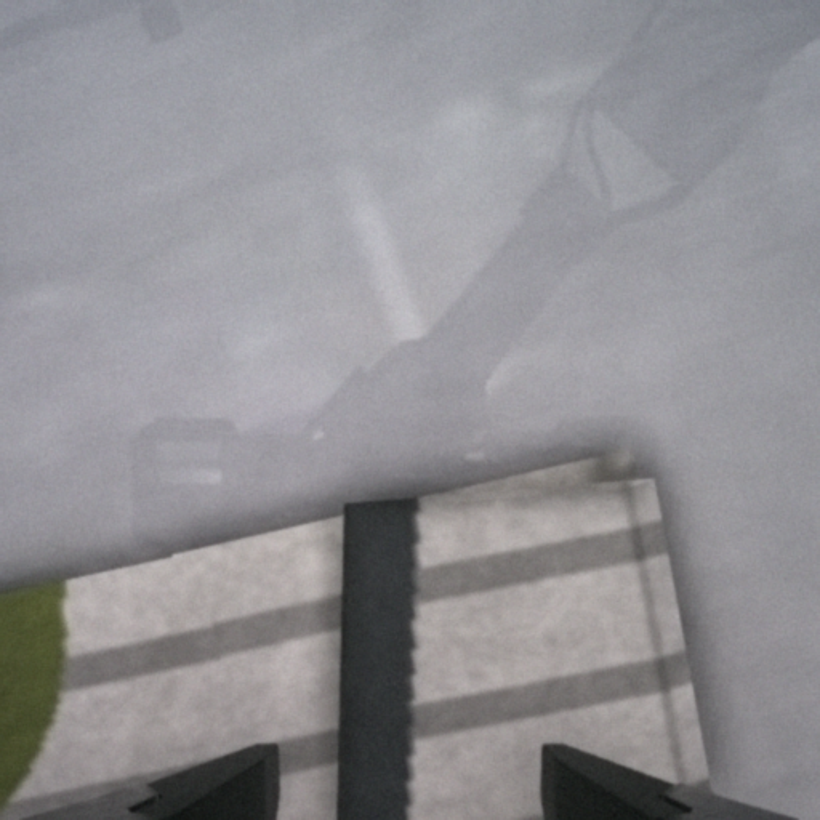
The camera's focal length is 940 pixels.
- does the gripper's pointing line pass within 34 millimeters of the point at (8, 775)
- Nope.
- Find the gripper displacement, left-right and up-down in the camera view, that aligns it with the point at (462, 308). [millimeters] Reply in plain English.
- Just 10 millimeters to the right and 71 millimeters up.
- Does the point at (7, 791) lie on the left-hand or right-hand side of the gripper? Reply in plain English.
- Left!
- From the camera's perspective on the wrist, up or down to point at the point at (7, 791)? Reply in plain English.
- Looks like down.
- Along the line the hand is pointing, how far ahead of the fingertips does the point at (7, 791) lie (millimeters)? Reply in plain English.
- About 31 millimeters, forward only.
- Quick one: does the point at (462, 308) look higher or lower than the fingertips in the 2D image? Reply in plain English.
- In the 2D image, the point at (462, 308) appears higher than the fingertips.
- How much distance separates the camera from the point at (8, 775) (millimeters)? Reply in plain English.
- 188 millimeters from the camera.
